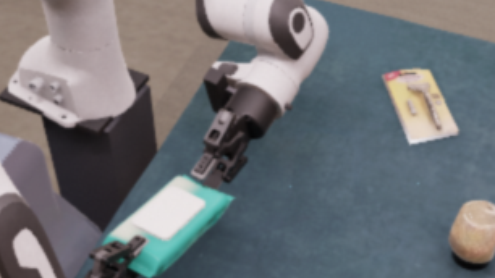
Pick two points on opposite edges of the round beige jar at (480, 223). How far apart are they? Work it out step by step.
True span ≈ 9.7 cm
Endpoints: (463, 259), (491, 203)
Span in pixels = √((491 − 463)² + (259 − 203)²) = 63 px
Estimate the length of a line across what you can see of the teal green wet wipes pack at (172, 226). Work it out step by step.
True span ≈ 9.3 cm
Endpoints: (148, 200), (190, 245)
Span in pixels = √((190 − 148)² + (245 − 200)²) = 62 px
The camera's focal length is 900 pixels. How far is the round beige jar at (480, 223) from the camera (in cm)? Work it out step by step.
Depth = focal length × true span / span in pixels = 900 × 9.7 / 63 = 138.6 cm
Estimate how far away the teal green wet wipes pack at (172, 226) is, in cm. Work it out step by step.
Depth = focal length × true span / span in pixels = 900 × 9.3 / 62 = 135.0 cm
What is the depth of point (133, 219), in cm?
125.6
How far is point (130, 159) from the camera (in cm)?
168.1
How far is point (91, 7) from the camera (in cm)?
141.9
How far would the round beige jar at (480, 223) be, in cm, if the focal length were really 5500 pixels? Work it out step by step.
Depth = focal length × true span / span in pixels = 5500 × 9.7 / 63 = 846.8 cm
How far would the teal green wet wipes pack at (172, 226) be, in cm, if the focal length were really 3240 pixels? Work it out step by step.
Depth = focal length × true span / span in pixels = 3240 × 9.3 / 62 = 486.0 cm
